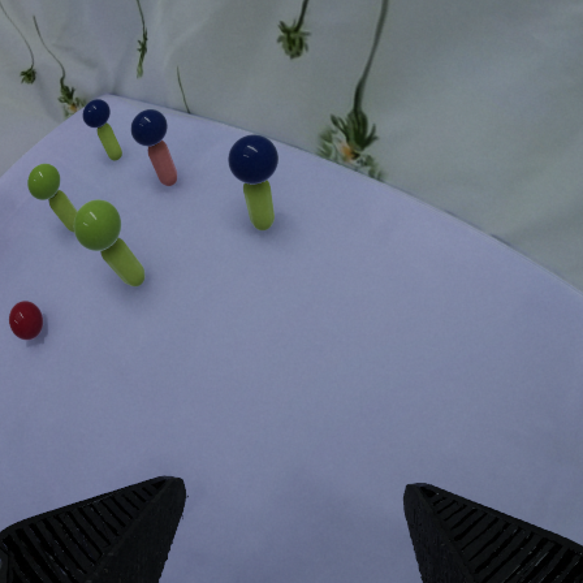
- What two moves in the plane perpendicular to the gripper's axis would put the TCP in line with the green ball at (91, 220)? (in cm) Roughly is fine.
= 13 to the left / 8 up
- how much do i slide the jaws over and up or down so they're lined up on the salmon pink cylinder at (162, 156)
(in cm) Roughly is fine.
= 14 to the left / 14 up
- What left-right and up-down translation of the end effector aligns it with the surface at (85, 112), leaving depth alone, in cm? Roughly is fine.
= 25 to the left / 21 up
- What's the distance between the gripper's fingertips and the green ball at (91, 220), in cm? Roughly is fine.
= 18
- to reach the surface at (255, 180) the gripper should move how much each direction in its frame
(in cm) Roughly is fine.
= 3 to the left / 10 up / 14 forward
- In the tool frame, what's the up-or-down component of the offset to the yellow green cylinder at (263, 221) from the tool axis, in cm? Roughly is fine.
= 7 up
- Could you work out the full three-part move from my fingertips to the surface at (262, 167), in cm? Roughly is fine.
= 3 to the left / 11 up / 13 forward
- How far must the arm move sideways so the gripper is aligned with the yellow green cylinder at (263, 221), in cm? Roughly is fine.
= 3 to the left
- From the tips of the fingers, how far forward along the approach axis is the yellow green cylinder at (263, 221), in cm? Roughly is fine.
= 18
